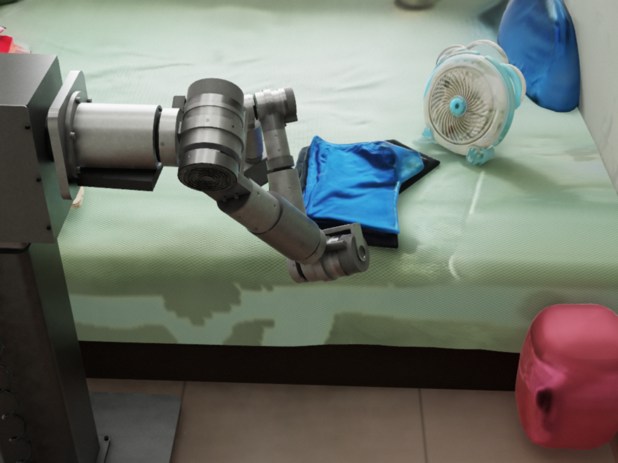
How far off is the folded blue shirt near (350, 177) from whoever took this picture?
1.98 m or so.
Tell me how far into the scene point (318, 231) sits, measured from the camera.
Its depth is about 1.52 m.
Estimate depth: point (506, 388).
I'd say 2.15 m.
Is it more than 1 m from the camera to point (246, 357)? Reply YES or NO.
YES
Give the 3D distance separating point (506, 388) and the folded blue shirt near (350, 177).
Estimated: 0.68 m.
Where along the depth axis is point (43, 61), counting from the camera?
1.34 m from the camera.
